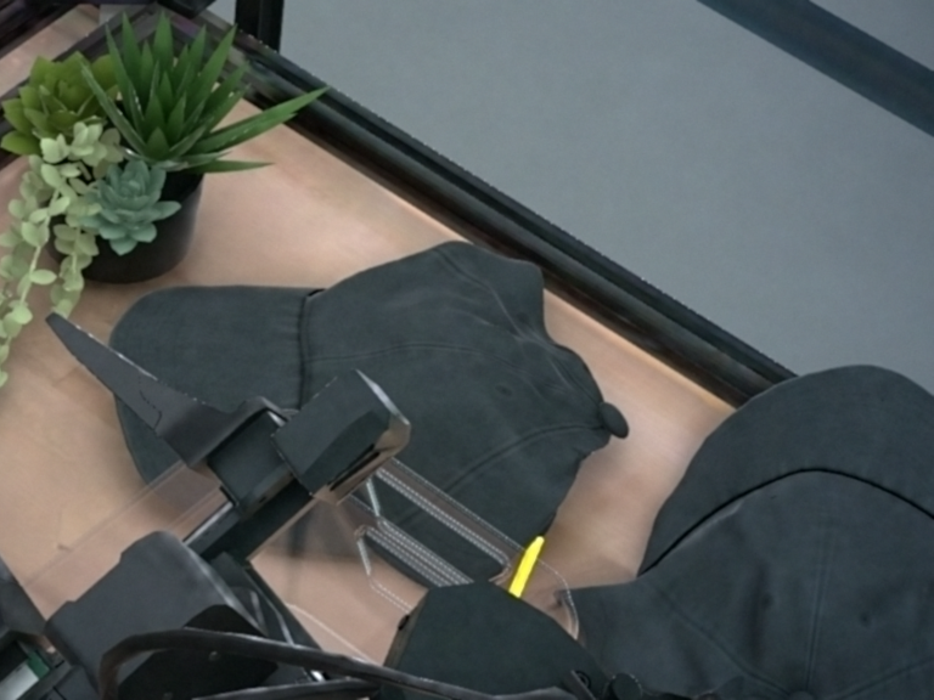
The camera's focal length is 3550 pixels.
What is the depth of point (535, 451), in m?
1.53
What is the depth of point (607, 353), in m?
1.63
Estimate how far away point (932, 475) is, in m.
1.53
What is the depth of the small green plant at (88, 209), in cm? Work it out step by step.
Real size: about 9.6 cm
Endpoints: (9, 132), (157, 276)
Size in pixels = sqrt((157 - 9)^2 + (276 - 132)^2) = 206 px
Distance from the camera = focal length * real size / size in pixels = 3550 * 9.6 / 206 = 165.4 cm
